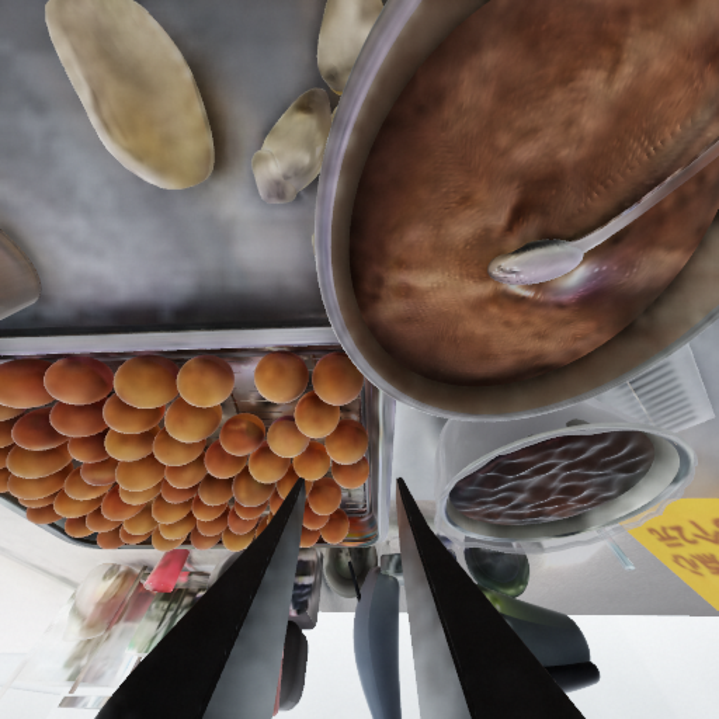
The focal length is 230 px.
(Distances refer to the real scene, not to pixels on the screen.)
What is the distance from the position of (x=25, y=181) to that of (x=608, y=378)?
356 mm

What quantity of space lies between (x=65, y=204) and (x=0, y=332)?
0.433 feet

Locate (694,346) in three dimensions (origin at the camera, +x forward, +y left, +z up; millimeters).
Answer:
(197, -284, 11)

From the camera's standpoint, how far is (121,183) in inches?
5.48

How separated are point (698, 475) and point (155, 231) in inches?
24.86

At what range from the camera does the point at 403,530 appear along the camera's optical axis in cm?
9.3

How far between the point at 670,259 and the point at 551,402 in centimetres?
8.4

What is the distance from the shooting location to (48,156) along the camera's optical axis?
133 mm

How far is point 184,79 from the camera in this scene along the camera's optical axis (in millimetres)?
101

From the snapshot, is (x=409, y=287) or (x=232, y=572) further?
(x=409, y=287)

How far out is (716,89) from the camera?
0.261ft

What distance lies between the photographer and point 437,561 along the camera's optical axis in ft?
0.23

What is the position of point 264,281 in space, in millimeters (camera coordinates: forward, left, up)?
(170, 69, 57)

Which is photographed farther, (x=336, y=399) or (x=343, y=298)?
(x=336, y=399)

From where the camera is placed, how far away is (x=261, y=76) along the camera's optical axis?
116mm

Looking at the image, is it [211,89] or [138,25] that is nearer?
[138,25]

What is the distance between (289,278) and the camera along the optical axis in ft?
0.55
